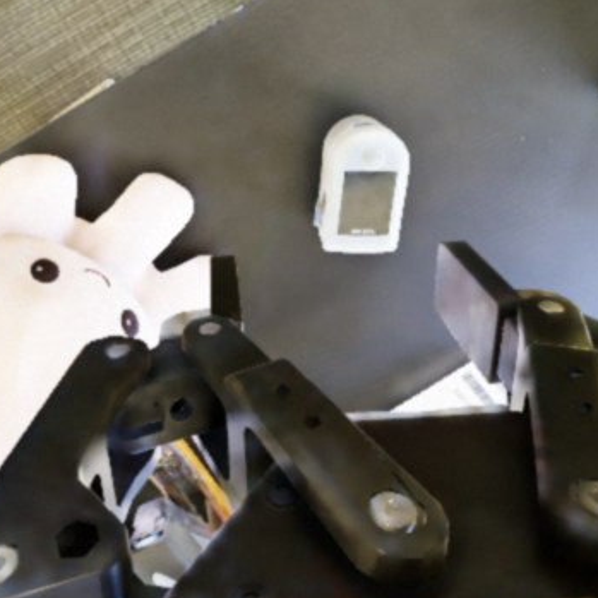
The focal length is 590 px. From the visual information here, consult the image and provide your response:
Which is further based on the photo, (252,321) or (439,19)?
(252,321)

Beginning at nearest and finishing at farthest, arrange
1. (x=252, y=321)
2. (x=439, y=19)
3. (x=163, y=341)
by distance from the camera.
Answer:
(x=163, y=341) < (x=439, y=19) < (x=252, y=321)

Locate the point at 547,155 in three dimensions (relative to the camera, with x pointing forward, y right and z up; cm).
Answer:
(31.1, 12.3, 7.4)

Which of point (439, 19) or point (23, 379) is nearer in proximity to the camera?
point (23, 379)

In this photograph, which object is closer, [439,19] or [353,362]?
[439,19]

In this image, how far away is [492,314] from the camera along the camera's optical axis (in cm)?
14.1

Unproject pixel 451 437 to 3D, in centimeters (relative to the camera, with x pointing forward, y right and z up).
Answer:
(9.9, 2.3, -2.1)

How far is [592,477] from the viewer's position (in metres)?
0.083

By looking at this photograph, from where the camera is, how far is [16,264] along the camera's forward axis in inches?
9.09

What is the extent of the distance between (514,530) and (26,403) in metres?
0.186

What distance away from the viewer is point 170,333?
130mm

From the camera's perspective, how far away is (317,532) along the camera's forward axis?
0.082 meters

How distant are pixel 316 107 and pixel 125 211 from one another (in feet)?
0.345

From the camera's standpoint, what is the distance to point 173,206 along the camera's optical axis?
0.283 metres

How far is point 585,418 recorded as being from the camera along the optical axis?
0.093 m

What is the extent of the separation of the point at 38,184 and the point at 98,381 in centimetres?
17.8

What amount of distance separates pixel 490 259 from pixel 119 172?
0.205 m

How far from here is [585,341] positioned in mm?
119

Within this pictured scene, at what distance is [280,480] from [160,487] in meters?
0.324

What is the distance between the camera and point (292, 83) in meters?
0.276

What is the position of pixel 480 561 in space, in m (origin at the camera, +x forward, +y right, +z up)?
(0.080, 0.021, -0.031)

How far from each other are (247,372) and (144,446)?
0.034 m

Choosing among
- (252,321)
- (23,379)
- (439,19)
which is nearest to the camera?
(23,379)
